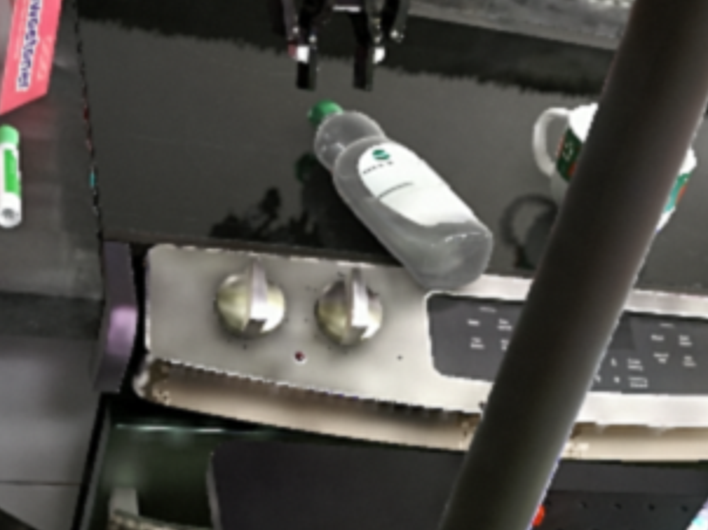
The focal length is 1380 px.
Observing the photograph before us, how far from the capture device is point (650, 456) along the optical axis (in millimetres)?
1149

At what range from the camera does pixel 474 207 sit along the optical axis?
1.231 meters

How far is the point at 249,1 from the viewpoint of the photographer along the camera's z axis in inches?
58.34

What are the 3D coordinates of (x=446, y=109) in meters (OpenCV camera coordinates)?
(0.094, -0.158, 1.388)

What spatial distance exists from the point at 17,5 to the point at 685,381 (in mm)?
626

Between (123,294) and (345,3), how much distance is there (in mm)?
357

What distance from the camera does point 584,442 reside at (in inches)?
43.89

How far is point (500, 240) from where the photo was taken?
3.916ft

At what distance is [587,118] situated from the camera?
1.262 m

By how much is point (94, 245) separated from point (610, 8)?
2.850 ft

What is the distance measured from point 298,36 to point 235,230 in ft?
0.642

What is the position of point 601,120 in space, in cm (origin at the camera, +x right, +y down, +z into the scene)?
(8.3, -4.8, 45.7)

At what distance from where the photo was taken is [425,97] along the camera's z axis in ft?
4.586

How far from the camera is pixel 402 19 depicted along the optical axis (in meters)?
1.230
